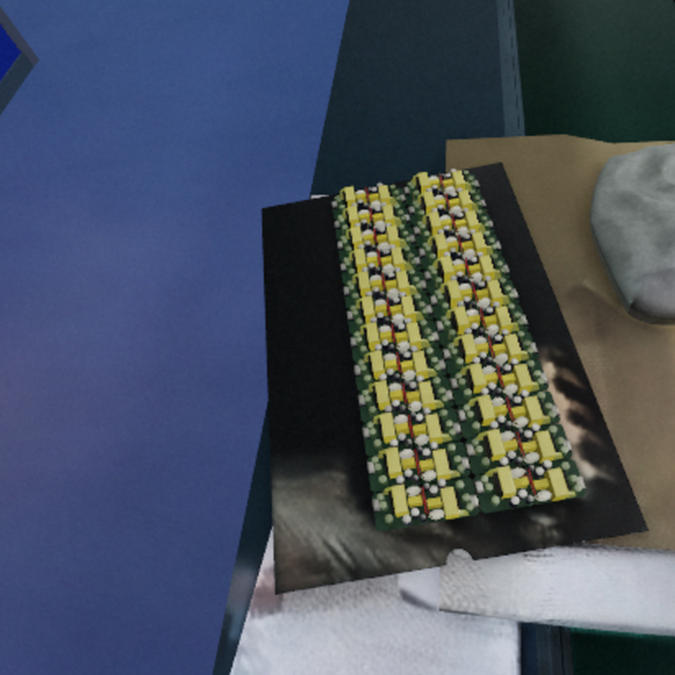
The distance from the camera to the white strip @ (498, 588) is 36.8 centimetres.
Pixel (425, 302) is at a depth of 53.2 centimetres.
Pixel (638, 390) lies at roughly 44.1 centimetres from the camera.
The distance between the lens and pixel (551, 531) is 37.6 centimetres.
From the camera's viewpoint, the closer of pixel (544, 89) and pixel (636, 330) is pixel (636, 330).
